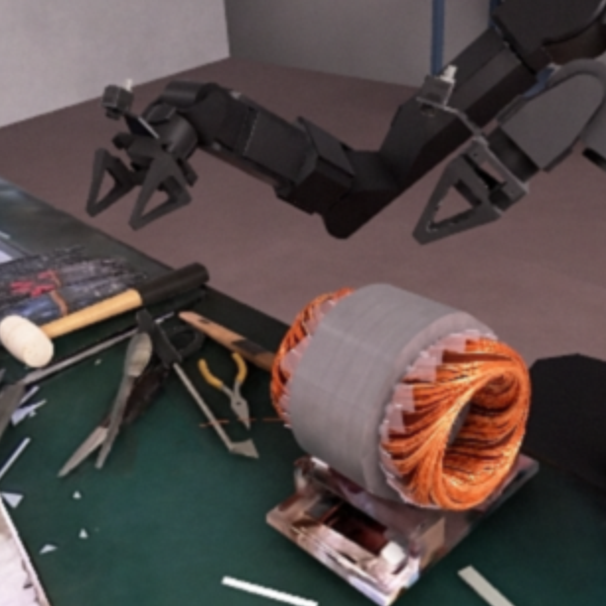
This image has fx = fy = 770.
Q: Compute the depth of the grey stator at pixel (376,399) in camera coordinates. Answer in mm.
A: 516 millimeters
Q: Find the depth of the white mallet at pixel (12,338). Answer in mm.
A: 856 millimeters
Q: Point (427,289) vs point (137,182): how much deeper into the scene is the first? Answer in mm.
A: 1562 millimeters
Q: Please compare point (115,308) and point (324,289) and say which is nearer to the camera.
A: point (115,308)
